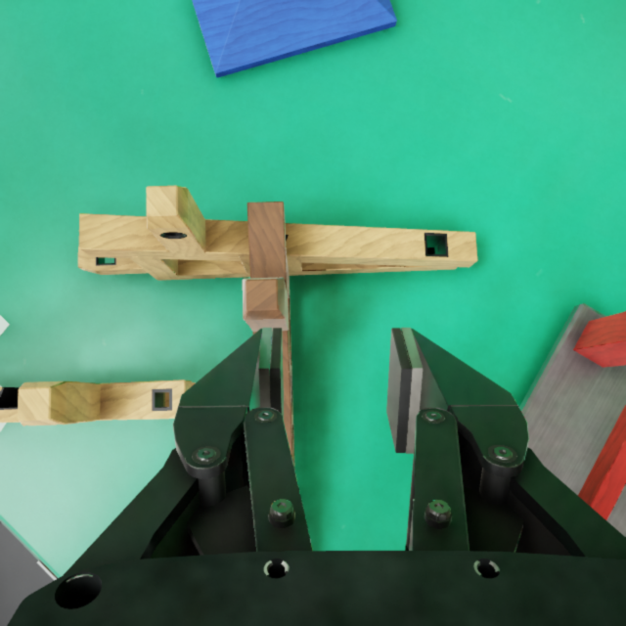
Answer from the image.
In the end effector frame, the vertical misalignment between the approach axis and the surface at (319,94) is 5.6 cm up.
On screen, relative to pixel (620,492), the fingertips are higher.
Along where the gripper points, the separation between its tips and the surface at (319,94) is 18.1 cm.
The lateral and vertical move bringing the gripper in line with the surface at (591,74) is 13.6 cm right and 6.5 cm up.
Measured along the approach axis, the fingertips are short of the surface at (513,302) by 12.5 cm.
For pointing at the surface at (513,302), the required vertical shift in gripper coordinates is down.
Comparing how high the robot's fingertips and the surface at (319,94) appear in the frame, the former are lower.
